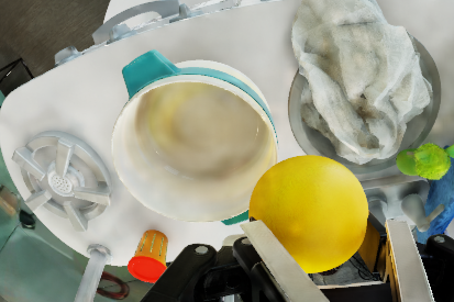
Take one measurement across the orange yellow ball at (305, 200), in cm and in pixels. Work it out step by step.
Real span ≈ 6.0 cm
Opposite edges: (271, 166), (357, 250)
Span in the image = √((357 − 271)² + (250 − 166)²) = 120 px
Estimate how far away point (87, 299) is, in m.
0.331
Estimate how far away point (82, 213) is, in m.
0.333
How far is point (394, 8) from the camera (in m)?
0.205
